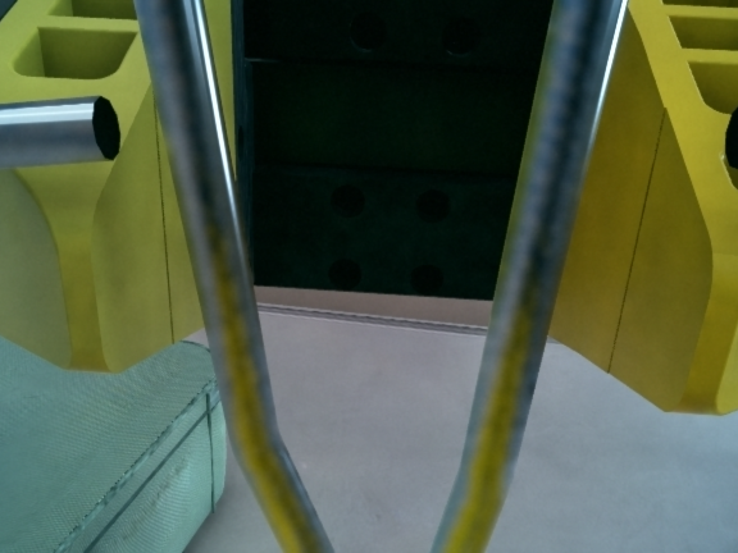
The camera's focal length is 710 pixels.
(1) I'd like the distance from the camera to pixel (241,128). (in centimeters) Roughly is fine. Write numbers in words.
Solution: Twelve centimetres.
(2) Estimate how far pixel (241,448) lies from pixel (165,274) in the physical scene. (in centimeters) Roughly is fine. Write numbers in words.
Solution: Two centimetres.
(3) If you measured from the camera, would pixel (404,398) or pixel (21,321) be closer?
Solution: Pixel (21,321).
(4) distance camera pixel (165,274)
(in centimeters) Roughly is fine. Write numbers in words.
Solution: Eight centimetres.
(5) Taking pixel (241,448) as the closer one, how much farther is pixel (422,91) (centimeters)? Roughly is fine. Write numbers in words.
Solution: Six centimetres.
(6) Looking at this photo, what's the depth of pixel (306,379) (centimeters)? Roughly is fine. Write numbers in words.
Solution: Fifty-nine centimetres.
